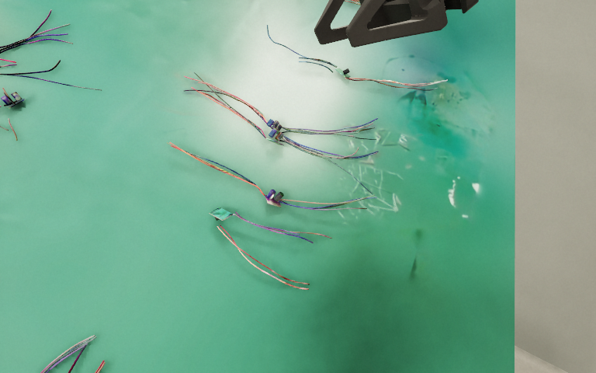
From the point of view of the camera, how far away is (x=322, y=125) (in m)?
0.470

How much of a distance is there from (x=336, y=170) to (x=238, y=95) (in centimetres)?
18.2

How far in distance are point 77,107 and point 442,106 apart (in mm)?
520

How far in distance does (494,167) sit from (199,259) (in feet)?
1.334

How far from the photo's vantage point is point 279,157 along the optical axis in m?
0.436

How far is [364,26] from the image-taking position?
0.248m

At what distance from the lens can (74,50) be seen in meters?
0.497

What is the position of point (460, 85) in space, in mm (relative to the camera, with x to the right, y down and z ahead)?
(263, -164, 539)

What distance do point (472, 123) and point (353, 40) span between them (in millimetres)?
334

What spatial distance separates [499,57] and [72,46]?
697 millimetres

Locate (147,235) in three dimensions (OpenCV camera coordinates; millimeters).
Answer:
(-166, 54, 368)

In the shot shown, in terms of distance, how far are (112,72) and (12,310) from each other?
0.326 m

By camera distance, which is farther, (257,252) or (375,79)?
(375,79)

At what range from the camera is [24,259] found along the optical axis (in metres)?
0.343

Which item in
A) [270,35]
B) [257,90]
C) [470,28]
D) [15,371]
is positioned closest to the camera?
[15,371]

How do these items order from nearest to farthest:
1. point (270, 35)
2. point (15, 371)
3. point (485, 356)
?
point (15, 371) < point (485, 356) < point (270, 35)

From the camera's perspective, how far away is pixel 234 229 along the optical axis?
1.249ft

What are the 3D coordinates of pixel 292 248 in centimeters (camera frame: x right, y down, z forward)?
(-0.7, 7.0, 37.6)

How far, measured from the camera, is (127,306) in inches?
13.00

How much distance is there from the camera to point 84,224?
0.367 metres

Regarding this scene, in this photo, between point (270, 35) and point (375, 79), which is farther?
point (270, 35)

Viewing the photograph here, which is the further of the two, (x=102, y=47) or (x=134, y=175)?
(x=102, y=47)

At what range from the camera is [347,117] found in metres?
0.481
